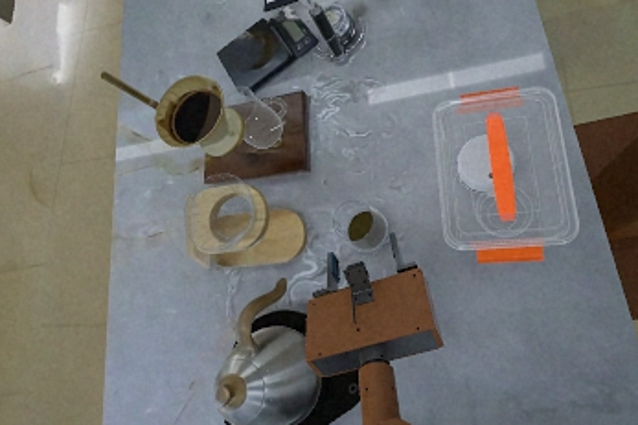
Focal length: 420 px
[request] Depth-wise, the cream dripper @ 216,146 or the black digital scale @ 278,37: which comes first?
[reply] The cream dripper.
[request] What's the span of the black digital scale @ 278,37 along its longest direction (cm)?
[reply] 19.0 centimetres.
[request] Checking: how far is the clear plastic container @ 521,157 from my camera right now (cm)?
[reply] 54.2 centimetres.
